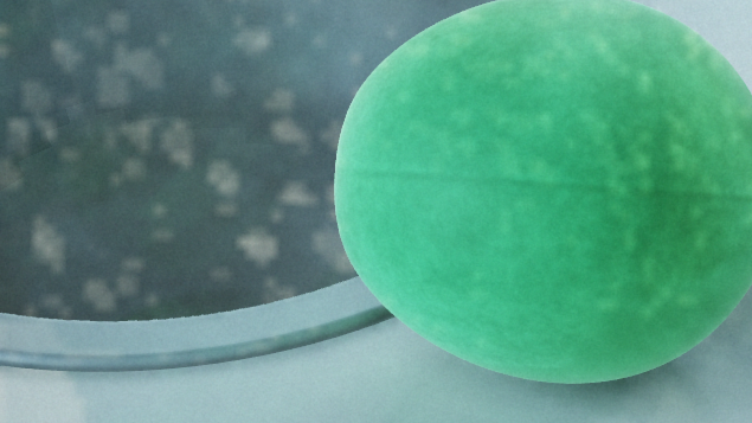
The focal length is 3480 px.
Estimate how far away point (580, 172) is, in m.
0.522
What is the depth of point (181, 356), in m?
0.570
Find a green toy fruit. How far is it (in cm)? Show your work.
Position in the image: (516, 190)
Endpoints: (469, 361), (646, 6)
Apparent span = sqrt((646 - 469)**2 + (361 - 6)**2) = 397 px
Physical span ~ 6.2 cm
Depth = focal length * physical span / apparent span = 3480 * 6.2 / 397 = 54.3 cm
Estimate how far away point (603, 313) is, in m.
0.528
